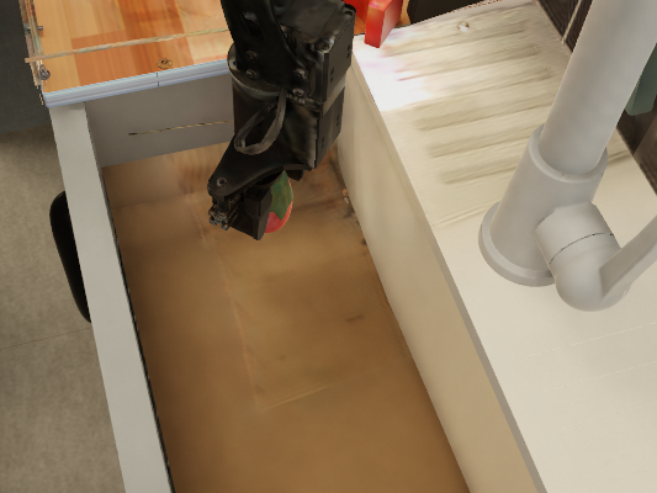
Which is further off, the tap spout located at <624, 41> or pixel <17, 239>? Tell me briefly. Probably pixel <17, 239>.
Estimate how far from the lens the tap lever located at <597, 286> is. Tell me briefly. 39.3 centimetres.
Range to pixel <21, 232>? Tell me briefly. Pixel <21, 232> sits about 107.7 centimetres away.
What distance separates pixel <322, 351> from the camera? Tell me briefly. About 54.9 centimetres.
